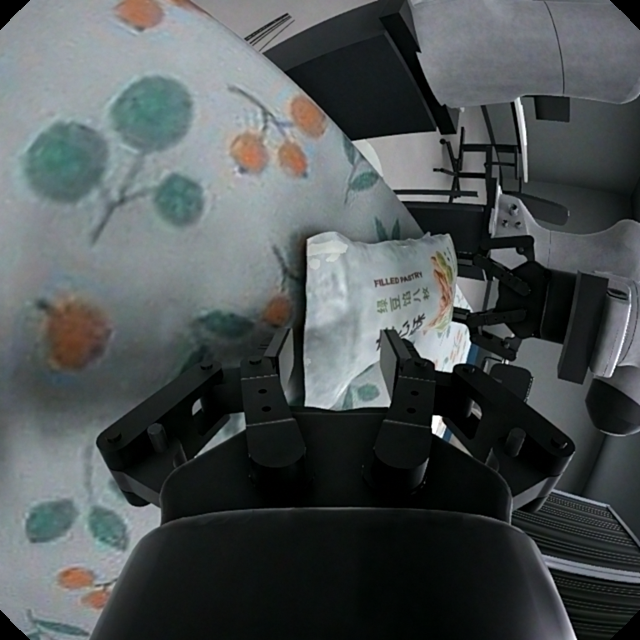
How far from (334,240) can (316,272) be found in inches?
0.87

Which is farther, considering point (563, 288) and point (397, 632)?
point (563, 288)

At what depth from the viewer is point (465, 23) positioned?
0.150 m

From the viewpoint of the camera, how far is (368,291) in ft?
0.615

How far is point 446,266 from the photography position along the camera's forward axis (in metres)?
0.262

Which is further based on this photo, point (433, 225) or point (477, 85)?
point (433, 225)

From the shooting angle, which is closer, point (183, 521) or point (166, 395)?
point (183, 521)

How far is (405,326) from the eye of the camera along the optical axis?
21.4 centimetres

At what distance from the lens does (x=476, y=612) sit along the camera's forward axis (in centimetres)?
1.3

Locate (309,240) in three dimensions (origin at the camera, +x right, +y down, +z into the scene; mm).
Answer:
(-5, -41, 151)

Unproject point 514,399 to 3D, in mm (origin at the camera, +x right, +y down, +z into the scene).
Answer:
(64, 26, 81)

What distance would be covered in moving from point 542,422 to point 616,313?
0.569ft

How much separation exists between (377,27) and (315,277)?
269 millimetres

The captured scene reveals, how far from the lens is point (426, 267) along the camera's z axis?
0.769 ft

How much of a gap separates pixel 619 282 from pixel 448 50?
0.266 meters

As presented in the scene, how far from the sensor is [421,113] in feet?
0.873

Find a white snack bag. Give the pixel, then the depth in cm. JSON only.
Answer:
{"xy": [389, 297], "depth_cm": 19.9}

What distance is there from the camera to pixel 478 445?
86 mm
